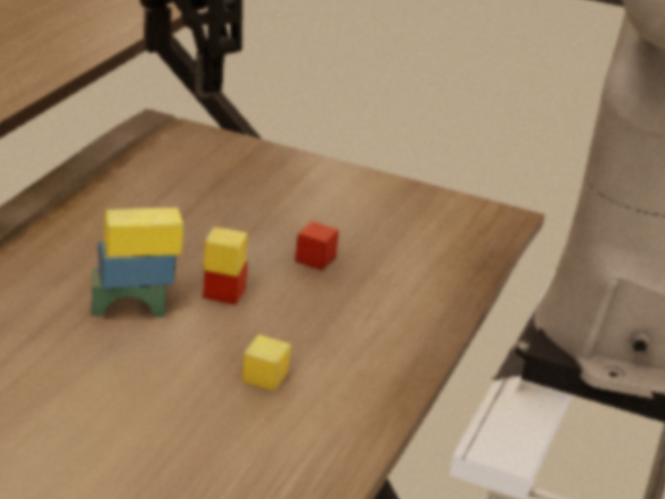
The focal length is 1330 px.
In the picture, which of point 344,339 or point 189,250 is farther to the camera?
point 189,250

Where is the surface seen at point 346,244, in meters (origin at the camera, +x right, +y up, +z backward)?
(0.013, 0.004, -1.255)

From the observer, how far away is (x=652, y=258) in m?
1.040

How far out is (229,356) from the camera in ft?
3.517

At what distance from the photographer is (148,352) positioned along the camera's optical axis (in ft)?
3.493

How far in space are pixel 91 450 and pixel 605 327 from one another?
0.415 metres

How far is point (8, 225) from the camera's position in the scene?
121.9cm

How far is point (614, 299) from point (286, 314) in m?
0.276

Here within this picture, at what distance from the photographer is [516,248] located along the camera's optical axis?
128.3 centimetres

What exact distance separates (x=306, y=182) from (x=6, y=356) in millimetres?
425

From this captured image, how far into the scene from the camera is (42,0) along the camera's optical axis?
53.84 inches

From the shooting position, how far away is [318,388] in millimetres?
1046

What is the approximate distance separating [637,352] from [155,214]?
0.405 meters

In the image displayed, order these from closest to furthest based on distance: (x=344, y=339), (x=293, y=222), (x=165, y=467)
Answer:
1. (x=165, y=467)
2. (x=344, y=339)
3. (x=293, y=222)

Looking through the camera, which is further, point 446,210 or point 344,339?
point 446,210

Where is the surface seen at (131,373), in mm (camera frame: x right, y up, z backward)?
(-157, -97, -1037)

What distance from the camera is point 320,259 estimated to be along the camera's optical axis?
3.946 ft
